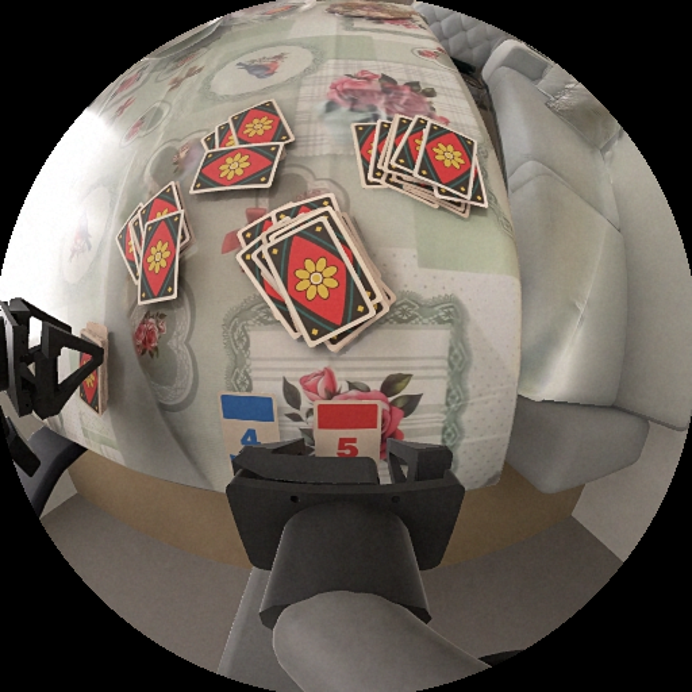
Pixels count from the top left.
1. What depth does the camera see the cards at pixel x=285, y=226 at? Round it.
Estimated at 17 cm.
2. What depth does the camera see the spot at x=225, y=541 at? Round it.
Estimated at 110 cm.
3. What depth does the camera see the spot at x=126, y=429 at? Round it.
Estimated at 19 cm.
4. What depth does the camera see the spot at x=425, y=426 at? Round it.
Estimated at 19 cm.
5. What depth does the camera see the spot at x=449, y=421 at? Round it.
Estimated at 19 cm.
